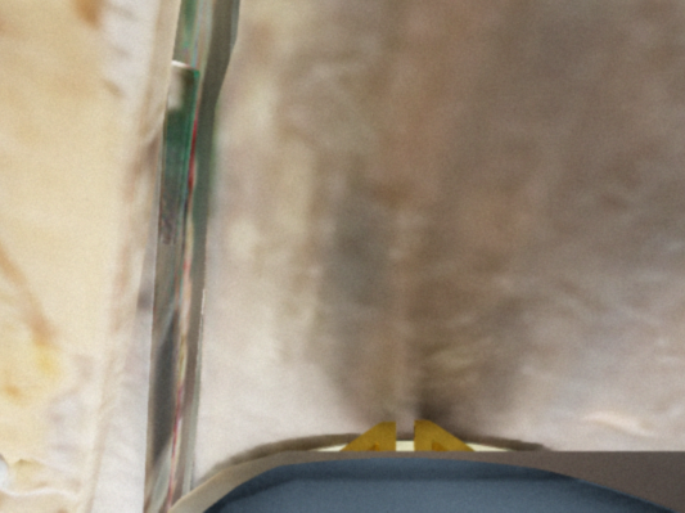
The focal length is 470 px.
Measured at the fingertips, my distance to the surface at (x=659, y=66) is 9.3 centimeters.
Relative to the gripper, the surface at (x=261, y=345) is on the left.
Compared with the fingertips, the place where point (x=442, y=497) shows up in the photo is lower.
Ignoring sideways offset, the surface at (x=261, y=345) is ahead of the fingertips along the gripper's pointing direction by 0.9 centimeters.
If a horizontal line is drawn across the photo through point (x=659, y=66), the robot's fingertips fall below it.
